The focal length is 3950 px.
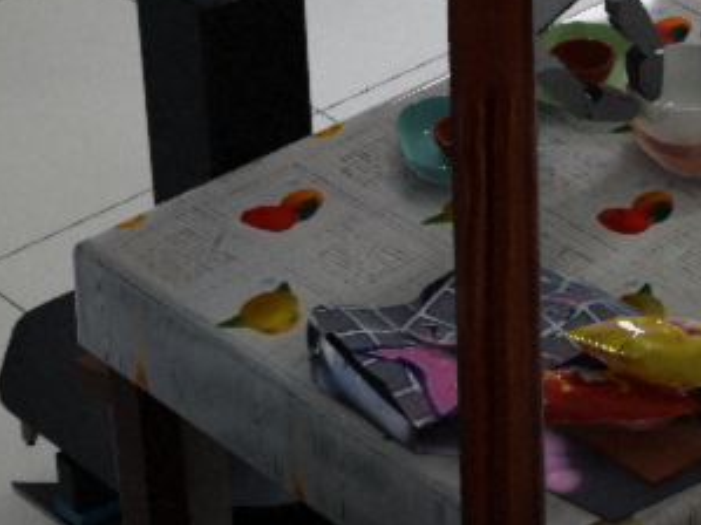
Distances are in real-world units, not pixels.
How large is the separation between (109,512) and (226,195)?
0.679m

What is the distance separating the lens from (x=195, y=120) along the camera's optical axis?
4.357 m

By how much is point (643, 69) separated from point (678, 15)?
1.118ft

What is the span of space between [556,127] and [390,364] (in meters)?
0.516

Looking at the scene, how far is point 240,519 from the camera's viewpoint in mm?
4558

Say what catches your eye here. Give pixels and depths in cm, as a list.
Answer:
- yellow chip bag (690, 359): 354.6 cm

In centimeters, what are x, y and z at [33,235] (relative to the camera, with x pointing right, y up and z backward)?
(-42.7, 3.6, -534.2)

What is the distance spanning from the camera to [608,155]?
4.040 metres

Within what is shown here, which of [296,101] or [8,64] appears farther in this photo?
[8,64]

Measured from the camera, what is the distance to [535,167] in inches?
125.70

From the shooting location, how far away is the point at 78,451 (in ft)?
14.697

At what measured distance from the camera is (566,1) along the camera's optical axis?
152.68 inches

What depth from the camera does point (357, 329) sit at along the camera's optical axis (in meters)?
3.711

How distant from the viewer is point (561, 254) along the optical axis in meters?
3.891

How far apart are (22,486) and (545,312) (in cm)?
108.9

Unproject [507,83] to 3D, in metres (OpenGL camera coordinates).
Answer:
(0.125, 0.143, -3.150)
